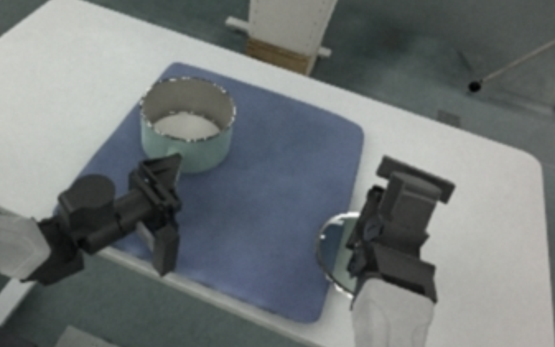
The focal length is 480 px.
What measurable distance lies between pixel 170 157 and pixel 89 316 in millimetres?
875

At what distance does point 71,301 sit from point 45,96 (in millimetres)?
756

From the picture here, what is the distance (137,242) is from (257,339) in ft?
2.773

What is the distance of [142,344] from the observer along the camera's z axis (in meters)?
1.399

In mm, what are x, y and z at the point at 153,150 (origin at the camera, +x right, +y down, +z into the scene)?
(-218, -41, 832)

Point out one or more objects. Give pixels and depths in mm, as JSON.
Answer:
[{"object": "green pot", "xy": [183, 111], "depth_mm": 952}]

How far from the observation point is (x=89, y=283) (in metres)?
1.479

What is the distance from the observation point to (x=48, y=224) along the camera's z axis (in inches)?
25.35

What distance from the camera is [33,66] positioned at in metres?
0.982

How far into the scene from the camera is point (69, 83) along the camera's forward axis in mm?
971

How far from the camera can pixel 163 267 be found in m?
0.686

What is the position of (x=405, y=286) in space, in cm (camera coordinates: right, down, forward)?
(12.3, 11.0, 48.7)

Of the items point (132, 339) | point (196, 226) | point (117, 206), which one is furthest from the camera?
point (132, 339)

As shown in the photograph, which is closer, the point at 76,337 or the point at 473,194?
the point at 473,194

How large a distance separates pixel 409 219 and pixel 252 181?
1.285ft

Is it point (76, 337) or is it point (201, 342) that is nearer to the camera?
point (76, 337)

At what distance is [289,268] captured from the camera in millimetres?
779

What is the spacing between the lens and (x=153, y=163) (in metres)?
0.756
